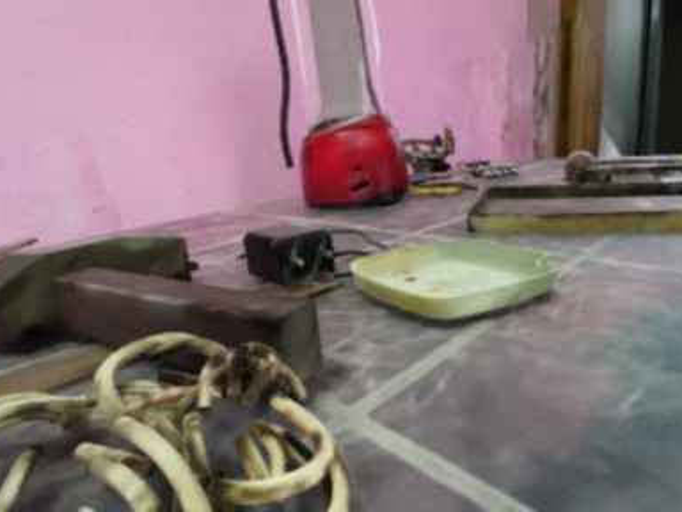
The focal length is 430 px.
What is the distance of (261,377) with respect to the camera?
11.2cm

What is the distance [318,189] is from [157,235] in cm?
27.7

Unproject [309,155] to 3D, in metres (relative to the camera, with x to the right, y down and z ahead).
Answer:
(-0.036, -0.122, 0.525)

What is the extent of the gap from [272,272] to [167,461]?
0.174 meters

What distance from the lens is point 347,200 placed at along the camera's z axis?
51.0 centimetres

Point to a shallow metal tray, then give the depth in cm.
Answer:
(586,210), 38.0 cm

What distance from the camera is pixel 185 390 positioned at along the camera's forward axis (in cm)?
11.1

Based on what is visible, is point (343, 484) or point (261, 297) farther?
point (261, 297)

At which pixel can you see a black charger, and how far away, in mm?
(288, 265), 252 mm

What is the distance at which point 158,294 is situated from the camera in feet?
0.584

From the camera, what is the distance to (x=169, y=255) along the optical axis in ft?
0.887

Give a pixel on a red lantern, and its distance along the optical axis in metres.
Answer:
[336,132], 0.508 metres

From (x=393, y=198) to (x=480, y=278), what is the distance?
0.290 metres

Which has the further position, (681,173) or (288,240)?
(681,173)

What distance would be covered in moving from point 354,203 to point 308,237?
26.0 cm

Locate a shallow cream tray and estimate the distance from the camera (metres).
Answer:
(418, 278), 0.252 metres

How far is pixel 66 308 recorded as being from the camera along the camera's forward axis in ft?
0.709

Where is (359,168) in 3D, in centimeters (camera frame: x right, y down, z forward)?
(2.3, -10.3, 50.4)

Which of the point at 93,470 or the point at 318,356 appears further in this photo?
the point at 318,356

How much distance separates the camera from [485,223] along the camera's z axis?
1.125 feet

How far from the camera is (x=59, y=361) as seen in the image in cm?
19.9
